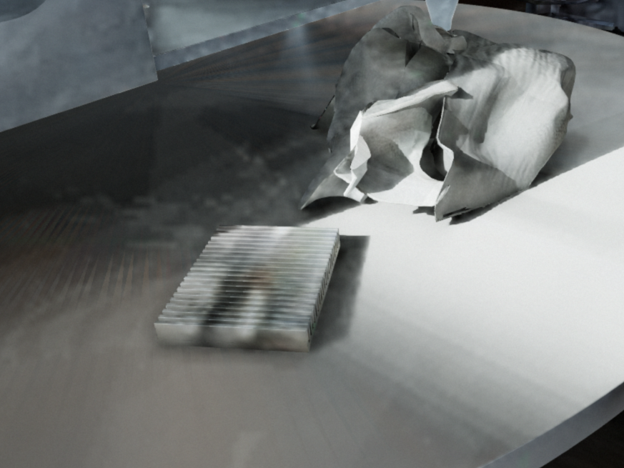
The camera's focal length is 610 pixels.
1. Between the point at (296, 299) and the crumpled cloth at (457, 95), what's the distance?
In the real scene, the point at (296, 299) and the crumpled cloth at (457, 95) are separated by 15.9cm, point to point.
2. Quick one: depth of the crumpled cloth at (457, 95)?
From where the picture was taken, the crumpled cloth at (457, 95) is about 33.2cm away.
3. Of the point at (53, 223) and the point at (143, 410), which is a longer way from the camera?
Ranking the point at (53, 223) and the point at (143, 410) by depth, the farther comes out as the point at (53, 223).
